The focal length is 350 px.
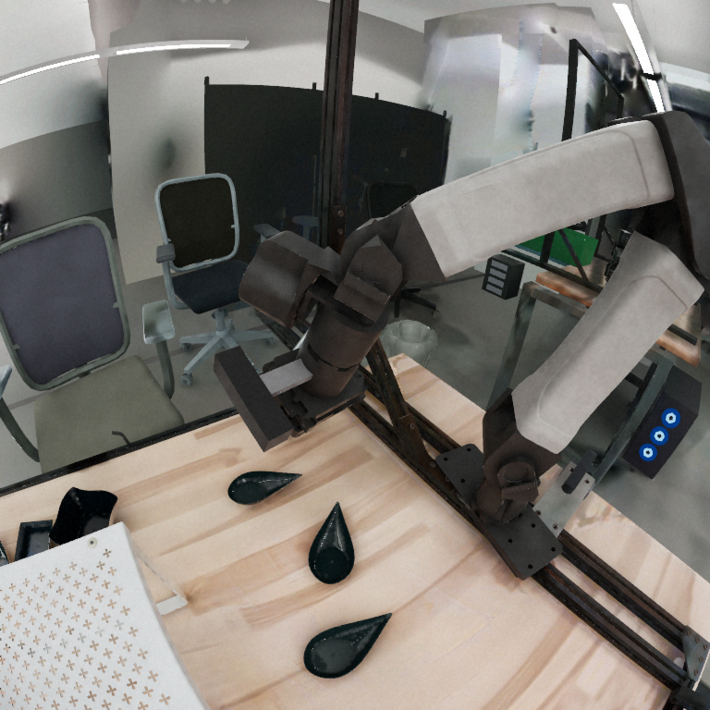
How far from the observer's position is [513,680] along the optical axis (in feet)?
0.686

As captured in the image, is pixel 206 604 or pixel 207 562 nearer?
pixel 206 604

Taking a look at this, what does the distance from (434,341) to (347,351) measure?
1.723 metres

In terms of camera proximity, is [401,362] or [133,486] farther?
[401,362]

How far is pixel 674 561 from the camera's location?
280 mm

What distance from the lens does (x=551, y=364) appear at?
0.269m

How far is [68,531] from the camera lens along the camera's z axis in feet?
0.950

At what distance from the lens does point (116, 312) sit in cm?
104.6

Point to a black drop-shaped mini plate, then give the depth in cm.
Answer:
(333, 556), 34.0 cm

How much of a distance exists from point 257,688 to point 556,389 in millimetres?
380

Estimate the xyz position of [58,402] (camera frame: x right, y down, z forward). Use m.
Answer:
(-1.028, 0.165, 0.892)

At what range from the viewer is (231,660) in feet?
0.745

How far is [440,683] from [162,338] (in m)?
0.968

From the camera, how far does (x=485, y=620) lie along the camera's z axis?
27.2cm

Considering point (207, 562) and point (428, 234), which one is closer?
point (428, 234)

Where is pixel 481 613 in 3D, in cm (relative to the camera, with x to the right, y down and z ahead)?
(13.4, 27.3, 28.0)

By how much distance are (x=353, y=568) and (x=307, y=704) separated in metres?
0.162

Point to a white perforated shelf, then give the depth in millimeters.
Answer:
[177,688], 111 millimeters

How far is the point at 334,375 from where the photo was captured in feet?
1.010
